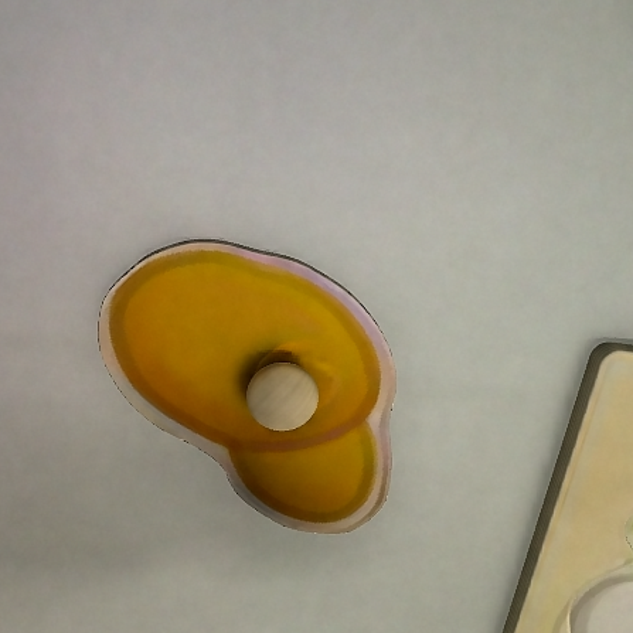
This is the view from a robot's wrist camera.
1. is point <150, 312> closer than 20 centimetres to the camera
yes
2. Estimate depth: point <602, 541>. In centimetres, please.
15.6 centimetres
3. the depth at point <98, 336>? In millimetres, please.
136 millimetres
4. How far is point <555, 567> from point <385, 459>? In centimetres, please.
4.6 centimetres
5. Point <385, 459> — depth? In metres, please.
0.149 metres
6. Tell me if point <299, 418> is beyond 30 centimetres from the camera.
no
